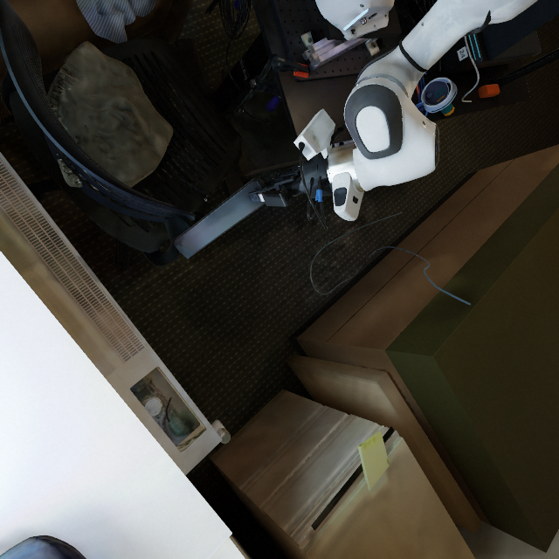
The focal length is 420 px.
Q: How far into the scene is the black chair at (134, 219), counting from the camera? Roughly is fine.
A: Approx. 1.1 m
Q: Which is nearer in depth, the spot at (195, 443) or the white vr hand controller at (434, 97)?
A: The spot at (195, 443)
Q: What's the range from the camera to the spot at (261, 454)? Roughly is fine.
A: Approx. 1.4 m
